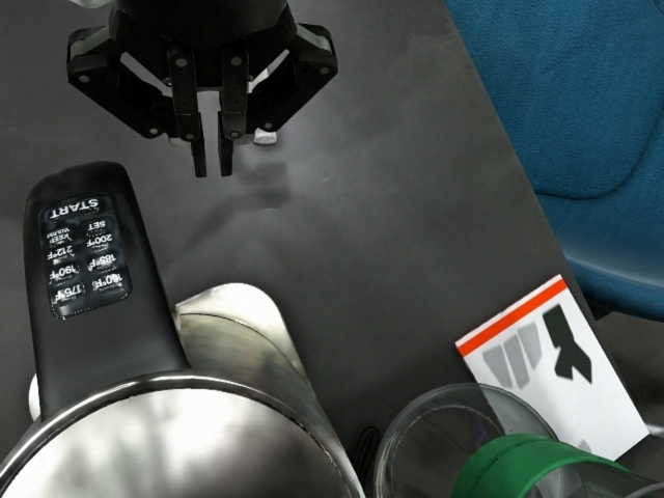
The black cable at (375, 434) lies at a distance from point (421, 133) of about 22.3 cm.
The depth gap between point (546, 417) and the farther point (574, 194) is 56.1 cm.
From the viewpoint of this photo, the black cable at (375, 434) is 41.8 cm away.
